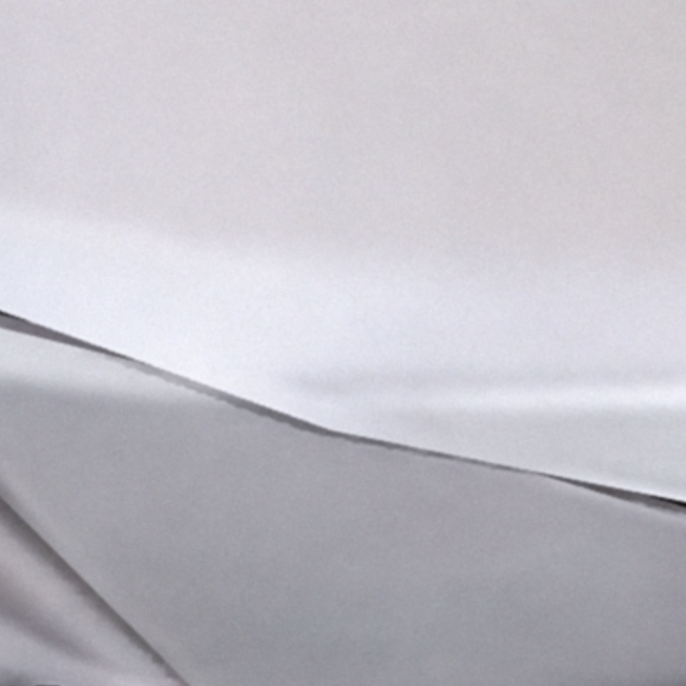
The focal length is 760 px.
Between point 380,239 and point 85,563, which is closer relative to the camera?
point 380,239

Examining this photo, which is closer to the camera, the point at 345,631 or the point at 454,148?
the point at 454,148

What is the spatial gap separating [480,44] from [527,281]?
0.022 meters

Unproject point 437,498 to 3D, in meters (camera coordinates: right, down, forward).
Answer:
(0.010, 0.017, 0.083)

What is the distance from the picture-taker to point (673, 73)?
0.066 meters

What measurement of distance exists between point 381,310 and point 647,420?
3.0cm

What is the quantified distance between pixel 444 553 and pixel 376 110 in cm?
5.0

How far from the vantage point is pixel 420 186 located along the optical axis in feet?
0.227

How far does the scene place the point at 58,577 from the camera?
4.00 inches

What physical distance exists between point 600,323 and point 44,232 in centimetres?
5.3

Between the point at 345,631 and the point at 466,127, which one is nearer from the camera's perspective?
the point at 466,127

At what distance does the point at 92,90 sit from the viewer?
2.63 inches

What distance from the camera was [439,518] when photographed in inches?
3.34

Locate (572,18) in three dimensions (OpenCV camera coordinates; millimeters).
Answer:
(20, -29, 65)

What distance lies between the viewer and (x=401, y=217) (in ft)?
0.230

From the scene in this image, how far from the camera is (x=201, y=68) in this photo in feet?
0.217

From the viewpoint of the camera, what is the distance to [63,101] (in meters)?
0.067

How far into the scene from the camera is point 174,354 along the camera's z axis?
74 mm

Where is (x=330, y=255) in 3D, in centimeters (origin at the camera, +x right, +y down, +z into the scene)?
(-0.1, -0.8, 7.1)

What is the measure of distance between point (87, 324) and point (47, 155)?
0.016 m

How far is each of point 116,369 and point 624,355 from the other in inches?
1.99
